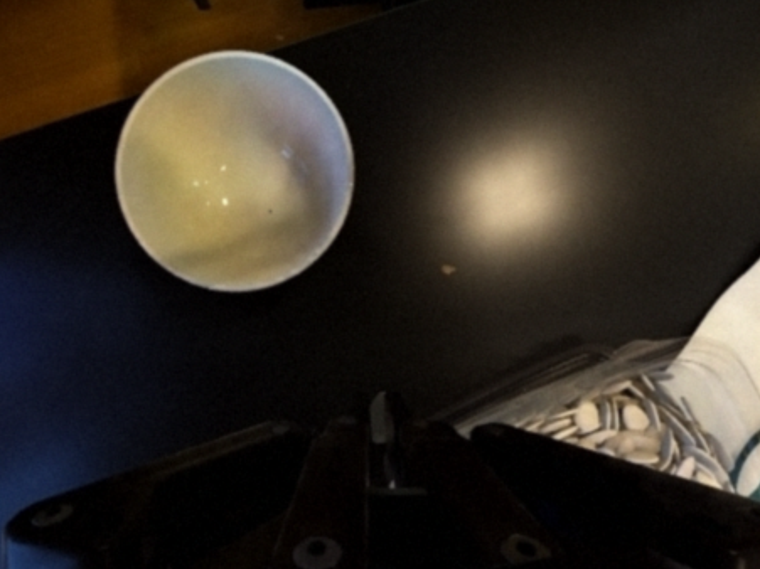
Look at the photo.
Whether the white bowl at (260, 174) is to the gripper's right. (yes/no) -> no
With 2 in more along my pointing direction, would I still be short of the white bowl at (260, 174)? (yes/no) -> yes
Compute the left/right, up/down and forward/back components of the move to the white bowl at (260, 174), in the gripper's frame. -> 2.8 in to the left / 5.0 in up / 3.4 in forward
